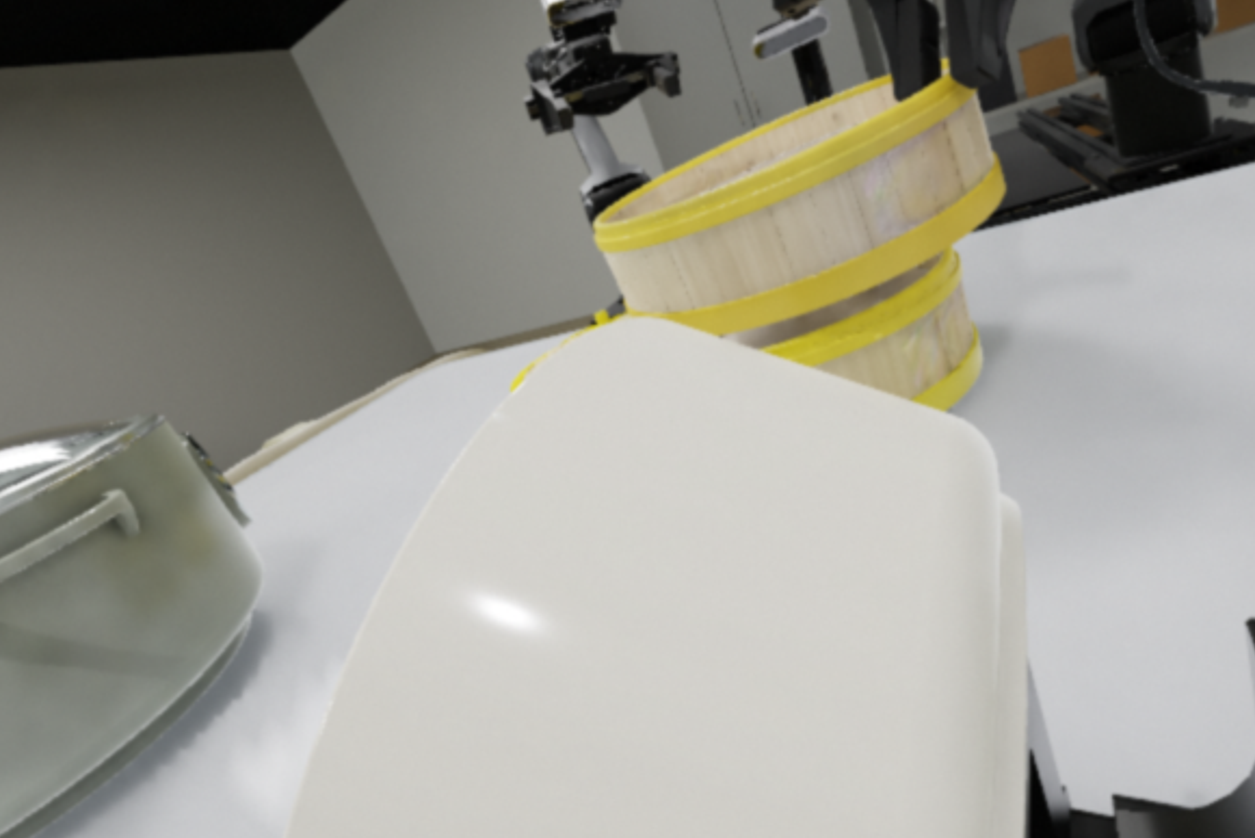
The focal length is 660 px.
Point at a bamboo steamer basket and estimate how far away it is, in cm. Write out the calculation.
Position in the image: (793, 256)
Opposite edges: (621, 290), (986, 134)
Span in pixels = √((986 - 621)² + (290 - 134)²) = 397 px
Real span ≈ 18.5 cm
Depth = focal length × real span / span in pixels = 660 × 18.5 / 397 = 30.8 cm
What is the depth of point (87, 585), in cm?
29.1
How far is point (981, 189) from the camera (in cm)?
30.1
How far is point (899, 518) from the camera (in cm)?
5.4
